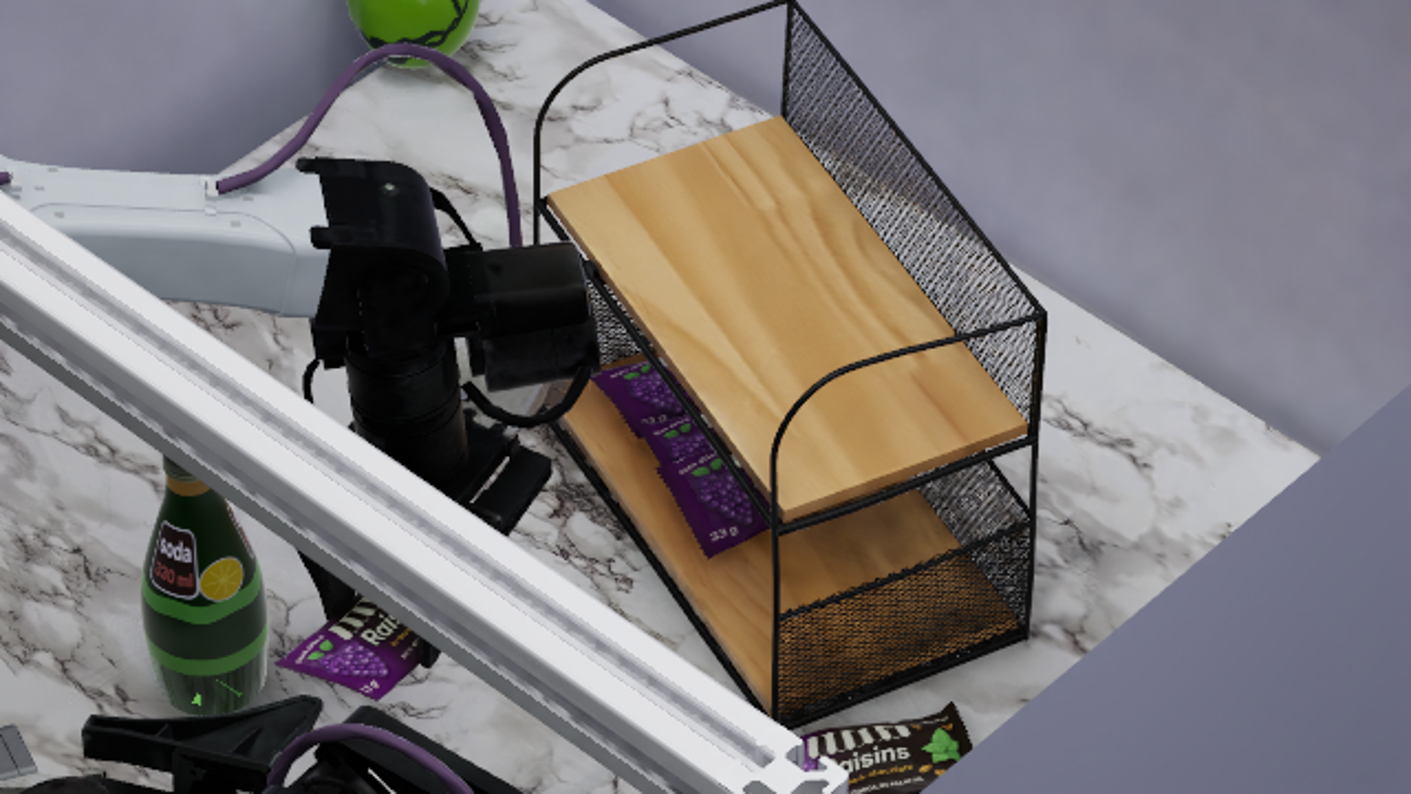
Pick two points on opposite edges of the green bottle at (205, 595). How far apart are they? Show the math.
Physical size ~ 6.8 cm
Edges: (141, 595), (266, 595)
Size in the image = 266 - 141 = 125 px
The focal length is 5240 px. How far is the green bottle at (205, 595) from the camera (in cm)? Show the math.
Distance from the camera = focal length * physical size / size in the image = 5240 * 6.8 / 125 = 285.1 cm
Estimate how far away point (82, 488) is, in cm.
302.8
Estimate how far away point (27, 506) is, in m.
3.018
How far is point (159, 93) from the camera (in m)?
3.220
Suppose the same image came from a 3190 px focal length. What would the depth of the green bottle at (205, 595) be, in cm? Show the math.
Distance from the camera = focal length * physical size / size in the image = 3190 * 6.8 / 125 = 173.5 cm
